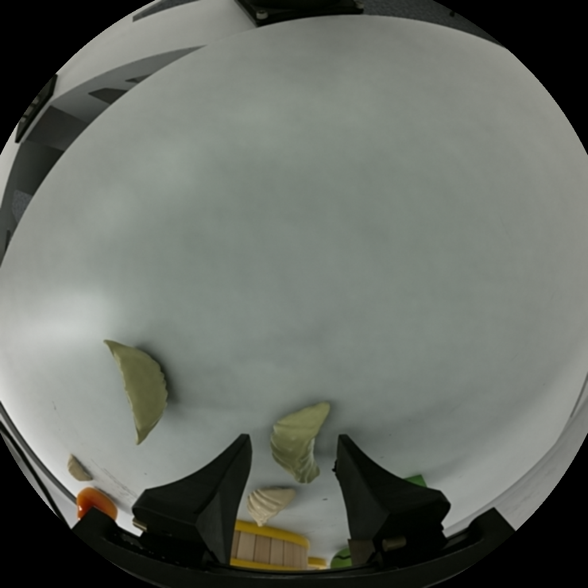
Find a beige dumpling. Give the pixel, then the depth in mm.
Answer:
(258, 500), 118 mm

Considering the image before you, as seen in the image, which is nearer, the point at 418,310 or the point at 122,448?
the point at 418,310

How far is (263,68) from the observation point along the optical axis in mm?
73

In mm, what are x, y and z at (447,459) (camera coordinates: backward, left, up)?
(-131, -141, -151)

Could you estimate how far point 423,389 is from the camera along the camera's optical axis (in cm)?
11.1

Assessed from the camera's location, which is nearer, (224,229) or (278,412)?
(224,229)

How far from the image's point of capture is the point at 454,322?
102mm

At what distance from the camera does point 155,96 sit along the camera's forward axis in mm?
74

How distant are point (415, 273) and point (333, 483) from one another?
6.46 inches

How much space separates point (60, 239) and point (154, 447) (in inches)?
6.69

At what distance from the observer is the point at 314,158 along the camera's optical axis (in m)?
0.09

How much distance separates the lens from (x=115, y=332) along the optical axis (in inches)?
4.05

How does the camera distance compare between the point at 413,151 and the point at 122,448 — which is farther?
the point at 122,448

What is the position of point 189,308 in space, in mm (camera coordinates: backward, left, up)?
(-100, 50, -7)

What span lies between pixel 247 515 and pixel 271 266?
9.87 inches

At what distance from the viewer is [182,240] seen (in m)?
0.09

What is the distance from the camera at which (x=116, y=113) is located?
0.07m

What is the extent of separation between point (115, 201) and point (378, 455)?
0.23 m

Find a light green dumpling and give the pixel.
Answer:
(136, 387)
